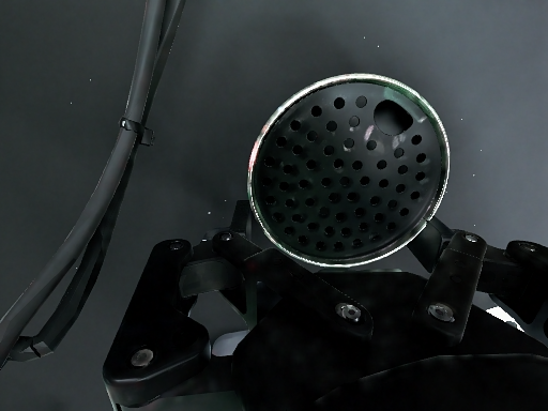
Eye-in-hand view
Check whether the perforated black disc near x=315, y=187 lies at a greater depth than pixel x=172, y=260. Yes
How far away from the viewer does the round black container near x=279, y=112 sit? 112 mm
For my depth test, please say which of pixel x=233, y=153 and pixel x=170, y=21 is the farther object. Pixel x=233, y=153
